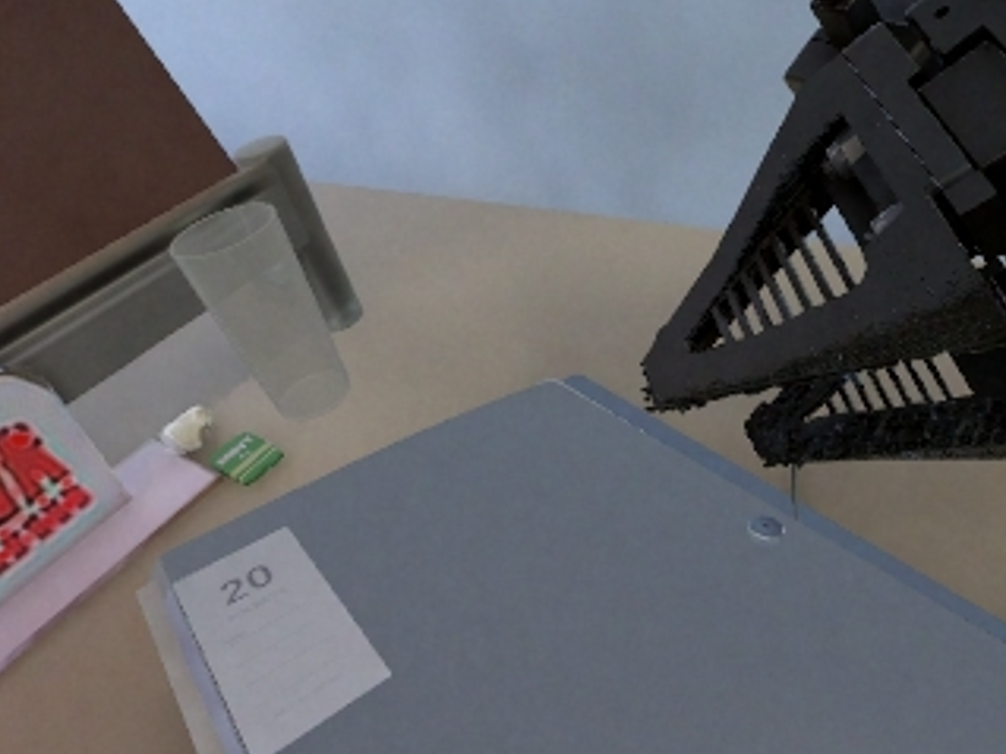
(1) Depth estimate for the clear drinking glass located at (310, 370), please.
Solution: 0.430 meters
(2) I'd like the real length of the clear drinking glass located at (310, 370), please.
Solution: 0.136 meters
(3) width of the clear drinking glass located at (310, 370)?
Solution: 0.055 meters
